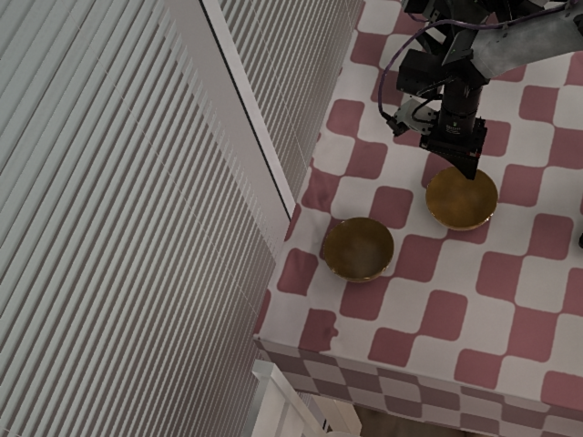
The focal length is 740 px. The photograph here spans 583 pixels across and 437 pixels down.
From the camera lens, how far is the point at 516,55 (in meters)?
1.006

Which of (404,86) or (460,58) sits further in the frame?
(404,86)

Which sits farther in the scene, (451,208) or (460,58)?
(451,208)

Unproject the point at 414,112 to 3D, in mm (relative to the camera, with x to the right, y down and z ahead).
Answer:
(193, -167, 1173)

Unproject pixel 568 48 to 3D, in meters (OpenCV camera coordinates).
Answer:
(0.355, -0.217, 0.950)

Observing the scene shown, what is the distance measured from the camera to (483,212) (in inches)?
50.28

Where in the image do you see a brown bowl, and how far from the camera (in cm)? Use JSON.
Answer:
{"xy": [450, 198], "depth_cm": 130.7}

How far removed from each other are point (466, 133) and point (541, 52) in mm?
234

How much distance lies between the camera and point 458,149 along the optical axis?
120.0 cm

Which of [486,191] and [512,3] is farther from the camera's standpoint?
[512,3]

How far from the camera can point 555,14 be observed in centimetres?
94.4

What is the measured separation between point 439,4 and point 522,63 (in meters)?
0.372

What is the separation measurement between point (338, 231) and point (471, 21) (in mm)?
426

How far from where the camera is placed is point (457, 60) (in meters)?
1.050

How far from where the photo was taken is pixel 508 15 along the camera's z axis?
135.6 cm

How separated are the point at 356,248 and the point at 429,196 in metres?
0.154

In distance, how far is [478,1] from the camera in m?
1.356

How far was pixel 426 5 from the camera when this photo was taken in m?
1.380
